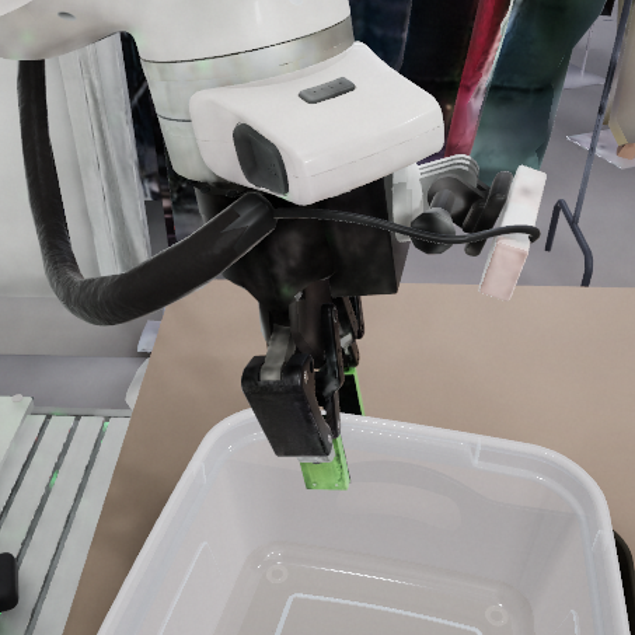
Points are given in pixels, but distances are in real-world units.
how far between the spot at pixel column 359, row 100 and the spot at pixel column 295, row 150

3.7 centimetres.

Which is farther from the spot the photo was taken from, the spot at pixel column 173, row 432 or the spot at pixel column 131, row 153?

The spot at pixel column 131, row 153.

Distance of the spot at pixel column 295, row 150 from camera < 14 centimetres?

No.

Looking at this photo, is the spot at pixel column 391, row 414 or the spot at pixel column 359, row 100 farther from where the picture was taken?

The spot at pixel column 391, row 414.

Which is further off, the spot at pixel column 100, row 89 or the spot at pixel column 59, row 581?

The spot at pixel column 100, row 89.

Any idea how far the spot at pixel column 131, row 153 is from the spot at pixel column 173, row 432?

156.3 centimetres.

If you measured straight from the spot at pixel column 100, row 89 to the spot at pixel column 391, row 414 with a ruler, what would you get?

159.0 centimetres.

